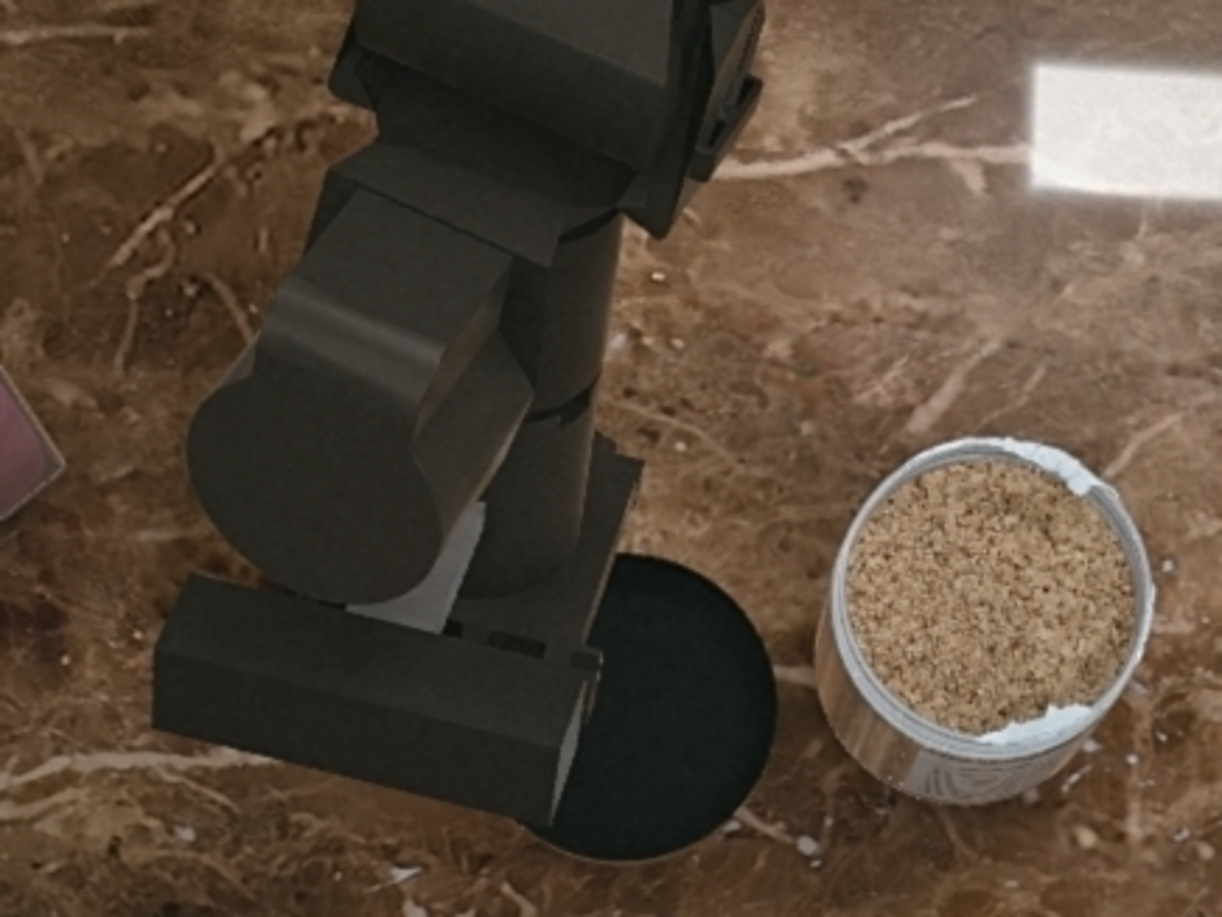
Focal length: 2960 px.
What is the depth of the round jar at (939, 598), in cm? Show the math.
True span ≈ 8.3 cm
Edges: (841, 545), (1118, 696)
Span in the image = √((1118 − 841)² + (696 − 545)²) = 315 px
Distance = focal length × true span / span in the image = 2960 × 8.3 / 315 = 78.0 cm
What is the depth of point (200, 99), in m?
0.898
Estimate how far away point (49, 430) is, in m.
0.876
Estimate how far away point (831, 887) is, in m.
0.855
